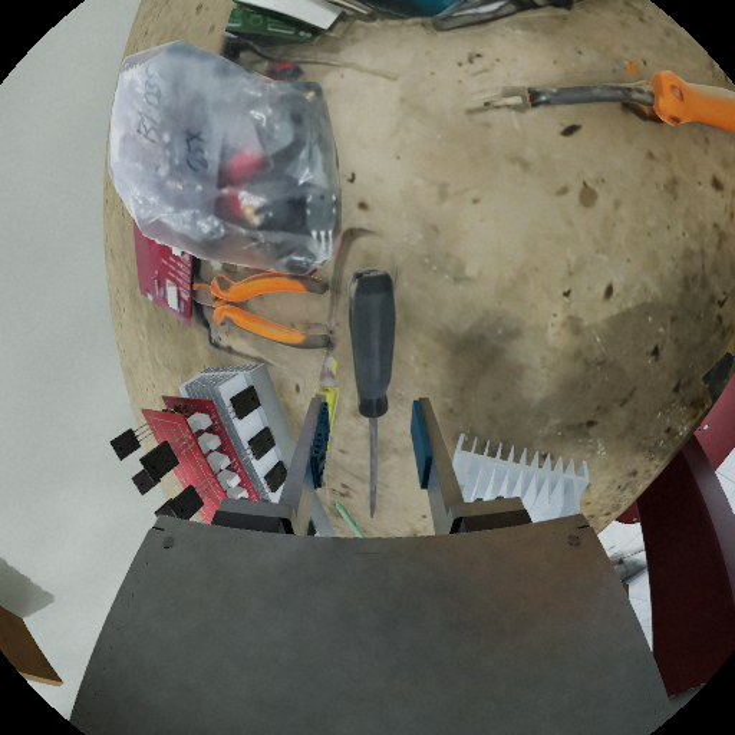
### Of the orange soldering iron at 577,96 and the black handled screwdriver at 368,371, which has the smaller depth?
The orange soldering iron.

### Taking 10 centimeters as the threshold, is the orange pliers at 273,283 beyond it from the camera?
Yes.

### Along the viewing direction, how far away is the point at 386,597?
~6.5 centimeters.

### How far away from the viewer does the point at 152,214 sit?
~20.2 centimeters.

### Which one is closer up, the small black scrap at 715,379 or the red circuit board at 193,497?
The small black scrap.

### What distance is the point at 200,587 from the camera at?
~6.3 centimeters.

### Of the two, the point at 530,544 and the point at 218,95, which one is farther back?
The point at 218,95.

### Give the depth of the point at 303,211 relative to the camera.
~18.0 centimeters.

